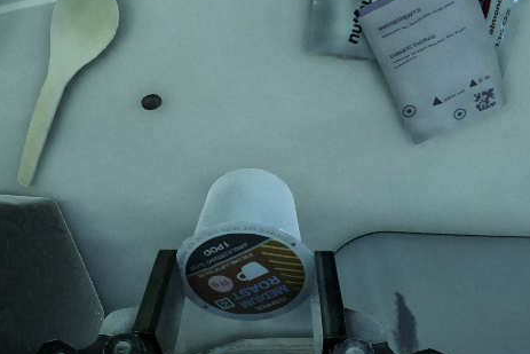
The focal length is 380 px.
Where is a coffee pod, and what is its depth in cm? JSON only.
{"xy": [267, 258], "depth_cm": 12.3}
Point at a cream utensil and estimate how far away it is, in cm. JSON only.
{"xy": [73, 15], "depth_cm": 15.7}
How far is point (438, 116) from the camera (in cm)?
18.5
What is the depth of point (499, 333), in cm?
16.7
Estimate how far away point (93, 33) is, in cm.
16.3
